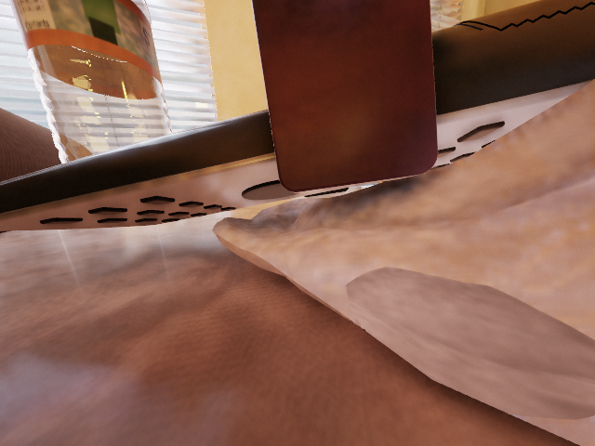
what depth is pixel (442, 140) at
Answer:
roughly 1.5 in
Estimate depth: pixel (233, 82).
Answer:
roughly 16.1 in
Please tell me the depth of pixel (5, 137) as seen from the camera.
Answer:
roughly 5.8 in
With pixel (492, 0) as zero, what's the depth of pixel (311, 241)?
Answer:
roughly -24.9 in
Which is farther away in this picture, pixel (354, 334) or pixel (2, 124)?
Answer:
pixel (2, 124)
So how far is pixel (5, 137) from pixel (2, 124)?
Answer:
roughly 0.7 in
